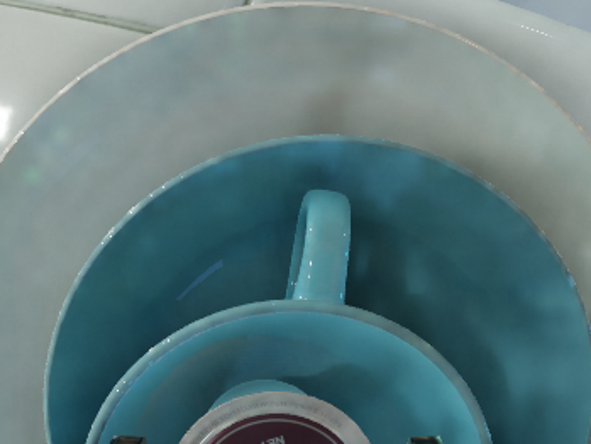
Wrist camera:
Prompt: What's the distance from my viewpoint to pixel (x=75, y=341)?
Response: 0.163 metres

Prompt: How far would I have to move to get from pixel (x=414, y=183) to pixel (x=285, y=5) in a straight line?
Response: 0.058 metres

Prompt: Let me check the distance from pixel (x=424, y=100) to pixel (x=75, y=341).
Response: 0.119 metres

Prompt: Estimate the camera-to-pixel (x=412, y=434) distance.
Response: 0.184 metres

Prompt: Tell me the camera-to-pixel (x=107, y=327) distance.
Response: 0.173 metres

